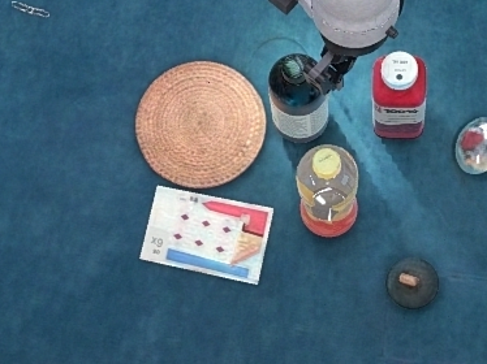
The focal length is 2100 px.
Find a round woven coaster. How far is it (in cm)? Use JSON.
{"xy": [173, 131], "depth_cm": 249.7}
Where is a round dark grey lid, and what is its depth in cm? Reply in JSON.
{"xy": [408, 289], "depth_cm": 240.9}
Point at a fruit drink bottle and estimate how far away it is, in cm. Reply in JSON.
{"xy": [319, 198], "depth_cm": 228.4}
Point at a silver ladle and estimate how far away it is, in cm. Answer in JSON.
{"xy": [479, 148], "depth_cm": 242.6}
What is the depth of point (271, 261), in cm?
244.6
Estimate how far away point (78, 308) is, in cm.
244.8
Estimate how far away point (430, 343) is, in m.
2.402
